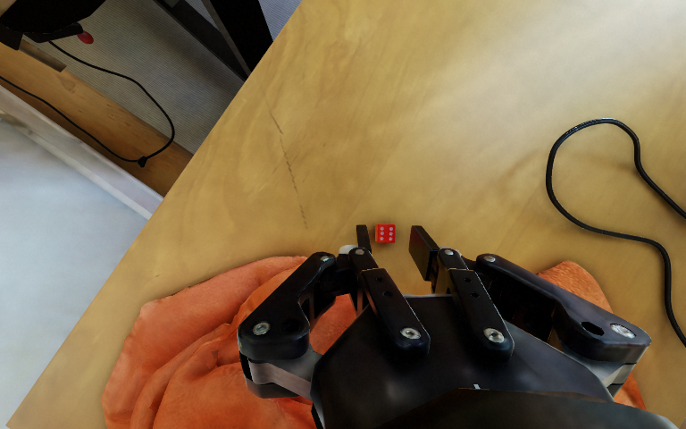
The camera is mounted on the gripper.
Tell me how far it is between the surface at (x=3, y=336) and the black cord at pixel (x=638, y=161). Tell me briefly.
Just about 28.3 inches.
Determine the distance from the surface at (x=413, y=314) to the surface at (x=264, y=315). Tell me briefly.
2.0 inches or so.
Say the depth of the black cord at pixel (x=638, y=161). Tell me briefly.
Depth: 7.7 inches.
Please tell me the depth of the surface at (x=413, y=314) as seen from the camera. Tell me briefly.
Roughly 3.0 inches from the viewpoint.
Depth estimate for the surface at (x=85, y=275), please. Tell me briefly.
Approximately 17.5 inches.
